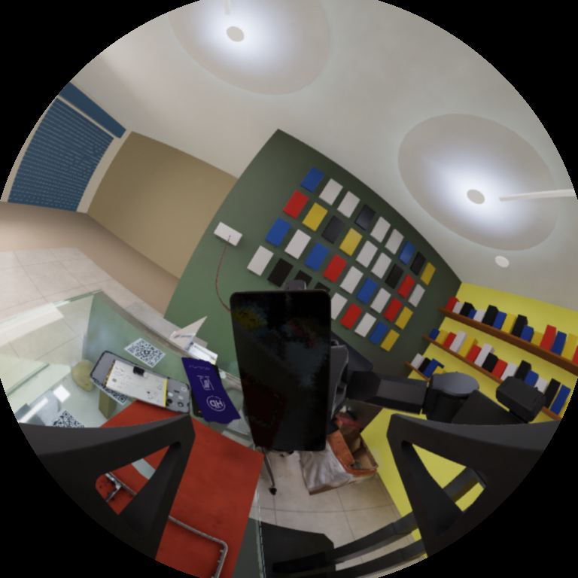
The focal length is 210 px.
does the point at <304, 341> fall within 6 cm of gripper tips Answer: No
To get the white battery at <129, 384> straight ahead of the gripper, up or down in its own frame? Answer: Down
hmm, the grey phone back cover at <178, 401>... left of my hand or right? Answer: Left
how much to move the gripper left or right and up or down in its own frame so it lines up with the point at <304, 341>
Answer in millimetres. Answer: 10 mm right / 26 mm up
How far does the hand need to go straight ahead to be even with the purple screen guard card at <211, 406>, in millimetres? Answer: 216 mm
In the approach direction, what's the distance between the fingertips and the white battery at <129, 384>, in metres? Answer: 0.140 m
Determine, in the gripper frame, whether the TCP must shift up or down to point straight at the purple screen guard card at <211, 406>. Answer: Down
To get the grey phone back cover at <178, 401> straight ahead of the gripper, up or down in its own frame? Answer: Down
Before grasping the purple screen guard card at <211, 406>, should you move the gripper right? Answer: No
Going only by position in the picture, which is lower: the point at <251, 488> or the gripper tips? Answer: The point at <251, 488>
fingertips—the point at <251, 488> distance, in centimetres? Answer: 22.9 cm
